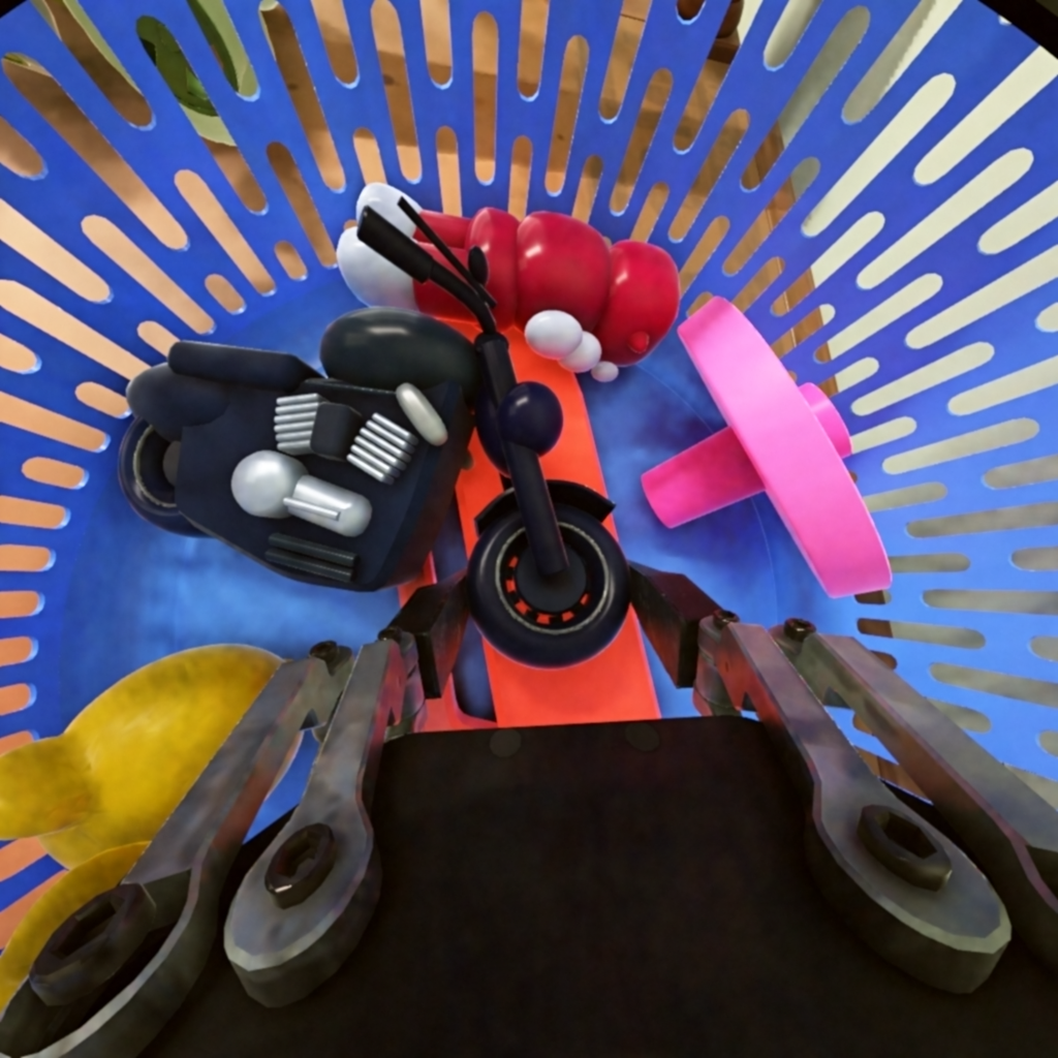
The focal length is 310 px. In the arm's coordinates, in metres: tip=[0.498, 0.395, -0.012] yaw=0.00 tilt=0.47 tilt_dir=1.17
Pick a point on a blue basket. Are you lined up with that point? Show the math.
Blue basket: pixel (769, 591)
Where the gripper would land: (542, 567)
Offset right in the picture ≈ 0.146 m
Offset up in the picture ≈ -0.020 m
Picture right, in the arm's axes = (cos(yaw), sin(yaw)) = (cos(0.00), sin(0.00)) = (1.000, 0.000)
Picture up, in the arm's axes = (-sin(yaw), cos(yaw)) = (0.000, 1.000)
Move = offset right × picture right + offset up × picture up = 0.146 × (1.000, 0.000) + (-0.020) × (0.000, 1.000) = (0.146, -0.020) m
New position = tip + move = (0.498, 0.395) + (0.146, -0.020) = (0.644, 0.375) m
Length of the move = √(0.146² + (-0.020)²) = 0.147 m
Lined up (within 0.02 m)? 0.147 ≥ 0.02, so no
